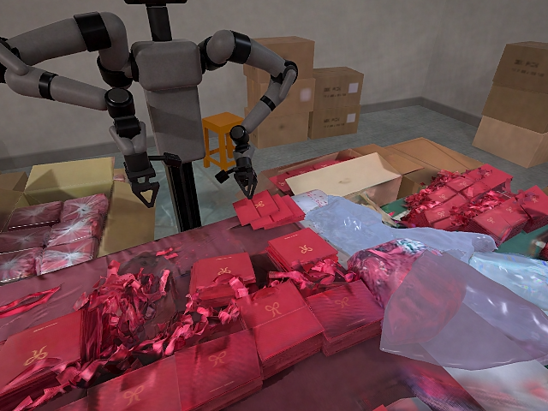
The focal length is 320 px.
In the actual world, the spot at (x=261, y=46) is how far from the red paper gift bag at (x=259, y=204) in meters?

0.525 metres

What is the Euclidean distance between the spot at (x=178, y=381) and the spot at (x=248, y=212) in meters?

0.615 metres

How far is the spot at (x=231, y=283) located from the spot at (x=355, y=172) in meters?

0.964 metres

